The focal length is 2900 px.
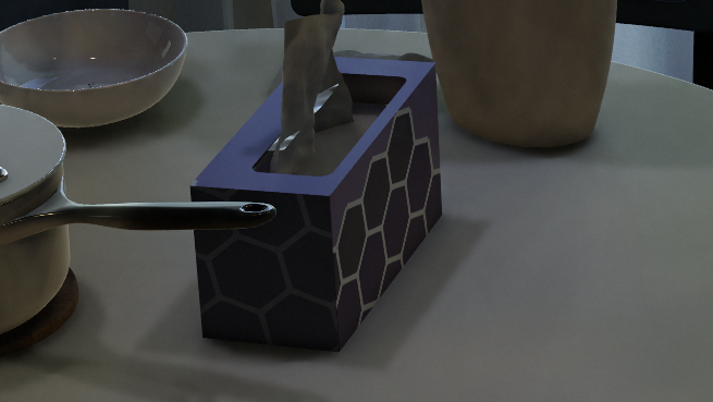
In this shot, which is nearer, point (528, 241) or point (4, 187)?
point (4, 187)

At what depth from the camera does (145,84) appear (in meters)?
2.389

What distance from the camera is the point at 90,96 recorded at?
237.2 cm

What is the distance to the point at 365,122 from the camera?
7.153 ft

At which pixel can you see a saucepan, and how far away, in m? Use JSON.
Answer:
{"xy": [32, 265], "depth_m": 2.060}

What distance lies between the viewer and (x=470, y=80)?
2335 mm

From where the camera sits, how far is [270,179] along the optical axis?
6.674 ft

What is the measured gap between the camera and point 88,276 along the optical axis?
2.185 metres

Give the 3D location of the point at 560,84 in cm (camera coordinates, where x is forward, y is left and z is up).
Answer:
(230.0, -16.2, 9.2)

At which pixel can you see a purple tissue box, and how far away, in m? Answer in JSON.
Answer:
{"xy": [344, 216], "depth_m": 2.036}

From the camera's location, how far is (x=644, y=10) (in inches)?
115.81

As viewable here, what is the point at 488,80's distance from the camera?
232.1cm

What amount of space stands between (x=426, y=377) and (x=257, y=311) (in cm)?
13.5

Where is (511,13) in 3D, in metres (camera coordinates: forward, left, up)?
(2.278, -0.122, 0.147)

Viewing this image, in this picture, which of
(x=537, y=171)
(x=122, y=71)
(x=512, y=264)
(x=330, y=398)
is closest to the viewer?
(x=330, y=398)

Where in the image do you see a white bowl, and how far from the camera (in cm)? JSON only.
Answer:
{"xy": [68, 50], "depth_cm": 252.2}

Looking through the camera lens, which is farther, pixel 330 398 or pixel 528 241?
pixel 528 241

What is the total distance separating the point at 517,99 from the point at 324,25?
27.5cm

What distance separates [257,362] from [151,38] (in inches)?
21.03

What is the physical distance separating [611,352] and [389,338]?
0.525ft
